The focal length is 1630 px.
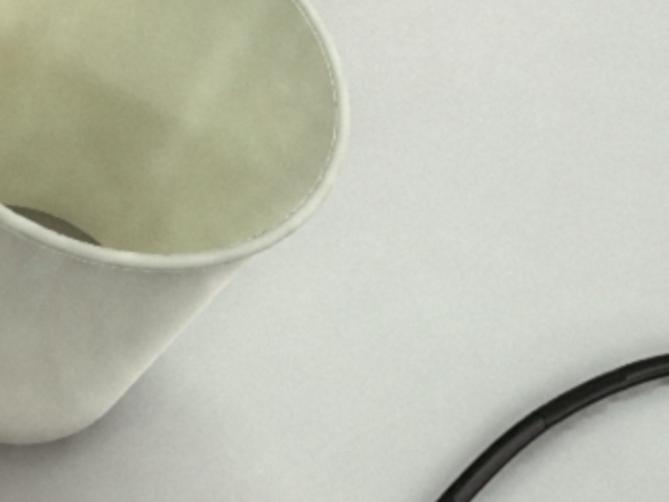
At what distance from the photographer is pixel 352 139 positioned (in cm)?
46.0

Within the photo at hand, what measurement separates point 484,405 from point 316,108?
131mm

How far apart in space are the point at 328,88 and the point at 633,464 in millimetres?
167

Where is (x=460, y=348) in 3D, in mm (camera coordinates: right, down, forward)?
(34, 26, 436)

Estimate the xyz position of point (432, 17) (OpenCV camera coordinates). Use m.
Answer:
(0.030, -0.071, 0.497)

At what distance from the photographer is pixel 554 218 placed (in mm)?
473

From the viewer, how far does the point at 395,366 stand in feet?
1.397

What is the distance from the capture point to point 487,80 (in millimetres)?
491

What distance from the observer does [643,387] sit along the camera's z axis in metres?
0.452

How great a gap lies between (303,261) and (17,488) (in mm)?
101

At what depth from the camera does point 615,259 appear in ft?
1.553

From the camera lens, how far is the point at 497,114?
0.486m

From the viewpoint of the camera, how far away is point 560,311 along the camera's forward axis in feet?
1.494

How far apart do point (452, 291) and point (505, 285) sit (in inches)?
0.68

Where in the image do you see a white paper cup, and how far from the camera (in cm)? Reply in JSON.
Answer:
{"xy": [82, 171], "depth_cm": 39.1}
